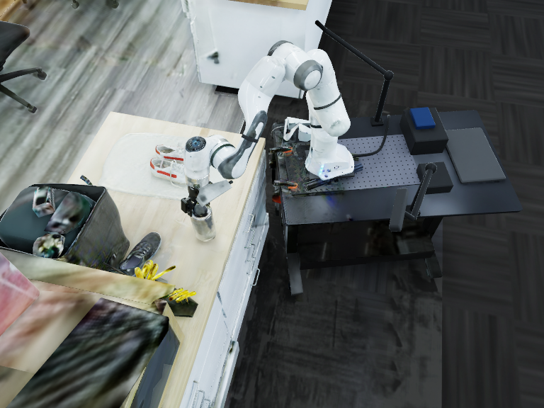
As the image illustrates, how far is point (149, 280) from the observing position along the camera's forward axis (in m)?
1.44

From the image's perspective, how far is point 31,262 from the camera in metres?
1.47

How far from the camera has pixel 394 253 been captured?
261.2 centimetres

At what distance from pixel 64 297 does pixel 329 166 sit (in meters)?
1.17

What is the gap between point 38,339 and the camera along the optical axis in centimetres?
133.5

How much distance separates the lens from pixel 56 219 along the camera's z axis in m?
1.59

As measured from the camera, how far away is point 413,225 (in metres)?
2.72

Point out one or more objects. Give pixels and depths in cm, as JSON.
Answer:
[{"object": "cabinet drawer", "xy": [217, 307], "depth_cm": 186.2}, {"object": "shut laptop", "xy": [462, 144], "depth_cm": 219.1}]

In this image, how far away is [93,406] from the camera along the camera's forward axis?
122.4cm

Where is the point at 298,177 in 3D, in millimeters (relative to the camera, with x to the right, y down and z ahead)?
(122, -122, 2100)

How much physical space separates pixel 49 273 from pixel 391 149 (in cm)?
155.7

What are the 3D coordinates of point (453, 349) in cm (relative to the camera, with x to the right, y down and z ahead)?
(99.2, 79.4, 249.3)

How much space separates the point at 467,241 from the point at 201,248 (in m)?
1.81

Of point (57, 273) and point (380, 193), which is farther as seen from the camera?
point (380, 193)

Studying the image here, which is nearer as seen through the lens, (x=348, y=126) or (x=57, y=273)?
(x=57, y=273)

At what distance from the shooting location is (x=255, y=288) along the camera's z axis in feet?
8.86

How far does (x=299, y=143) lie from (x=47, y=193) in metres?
1.14

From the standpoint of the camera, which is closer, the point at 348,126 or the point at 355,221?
the point at 348,126
